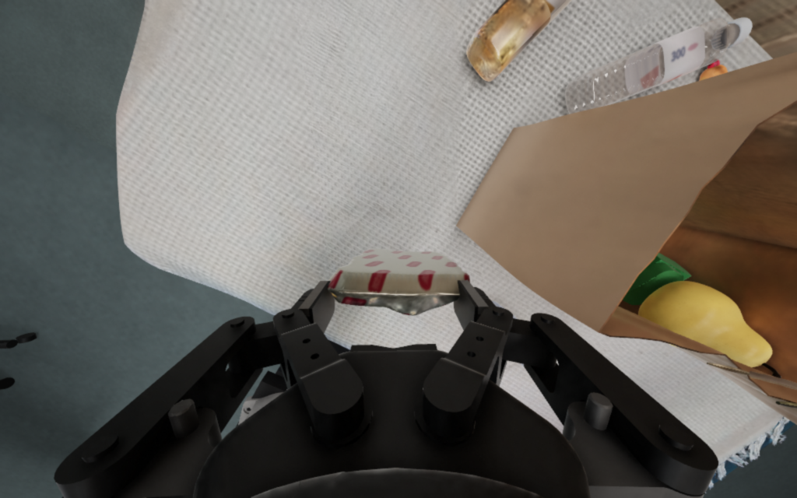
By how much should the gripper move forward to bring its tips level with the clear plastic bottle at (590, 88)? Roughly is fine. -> 8 in
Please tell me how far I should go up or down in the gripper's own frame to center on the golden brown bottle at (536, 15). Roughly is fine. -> Up: 10 in
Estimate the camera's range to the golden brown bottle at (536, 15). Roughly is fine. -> 11 in
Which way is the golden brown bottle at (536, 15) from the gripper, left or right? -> Right
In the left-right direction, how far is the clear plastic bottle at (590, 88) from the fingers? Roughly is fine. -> Right: 10 in
